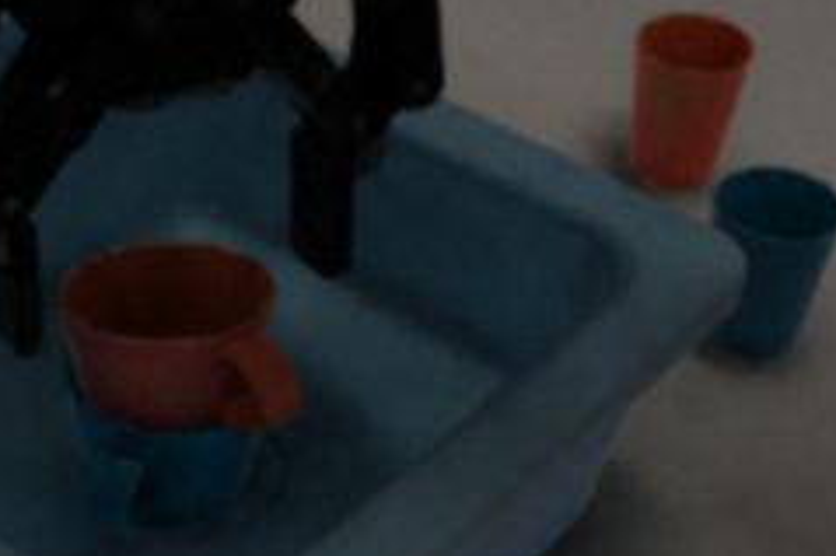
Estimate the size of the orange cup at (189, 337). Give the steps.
Actual span ≈ 5.3 cm
Edges: (67, 337), (269, 337)
Apparent span = 269 - 67 = 202 px
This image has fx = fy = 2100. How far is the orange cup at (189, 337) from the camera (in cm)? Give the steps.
Distance from the camera = focal length × actual span / apparent span = 2100 × 5.3 / 202 = 55.1 cm
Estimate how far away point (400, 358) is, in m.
0.640
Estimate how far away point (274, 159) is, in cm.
66.5
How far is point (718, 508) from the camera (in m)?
0.641
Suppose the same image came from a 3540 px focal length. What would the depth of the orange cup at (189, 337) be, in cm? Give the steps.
Distance from the camera = focal length × actual span / apparent span = 3540 × 5.3 / 202 = 92.9 cm
